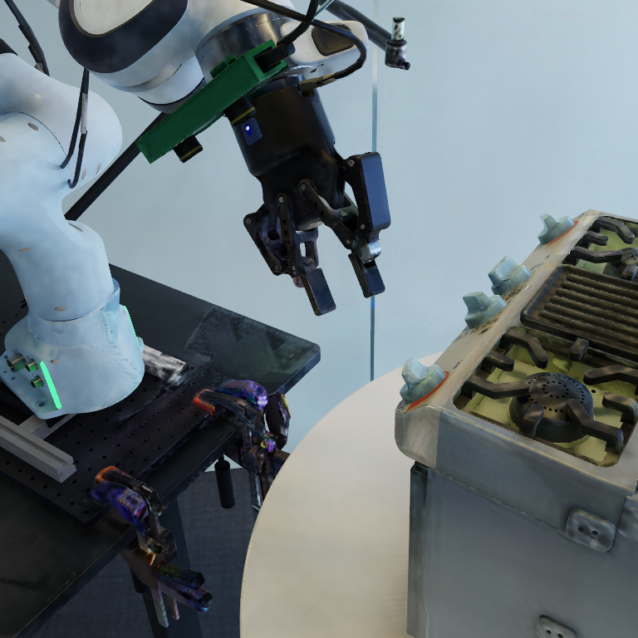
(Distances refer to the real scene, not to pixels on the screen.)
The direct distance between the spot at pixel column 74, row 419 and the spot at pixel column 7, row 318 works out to 31.5 centimetres.
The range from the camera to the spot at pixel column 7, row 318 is 123.9 centimetres.
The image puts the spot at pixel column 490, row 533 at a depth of 58.5 centimetres.
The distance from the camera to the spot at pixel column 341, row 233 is 56.1 centimetres.
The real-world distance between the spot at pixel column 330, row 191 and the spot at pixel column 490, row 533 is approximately 30.1 centimetres.
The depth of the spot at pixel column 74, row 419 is 102.9 centimetres.
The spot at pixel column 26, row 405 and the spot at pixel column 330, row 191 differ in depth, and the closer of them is the spot at pixel column 330, row 191.
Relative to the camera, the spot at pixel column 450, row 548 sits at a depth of 62.8 centimetres.
